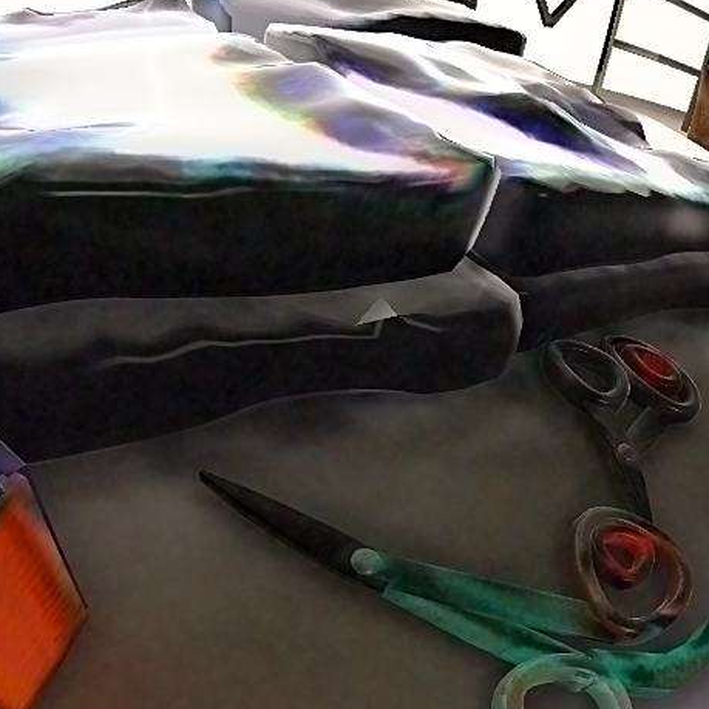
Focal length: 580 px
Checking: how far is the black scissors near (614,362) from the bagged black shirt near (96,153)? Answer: 21.0 centimetres
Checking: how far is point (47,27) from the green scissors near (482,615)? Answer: 48.5 centimetres
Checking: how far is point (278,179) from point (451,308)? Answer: 6.7 centimetres
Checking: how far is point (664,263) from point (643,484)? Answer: 13.2 centimetres
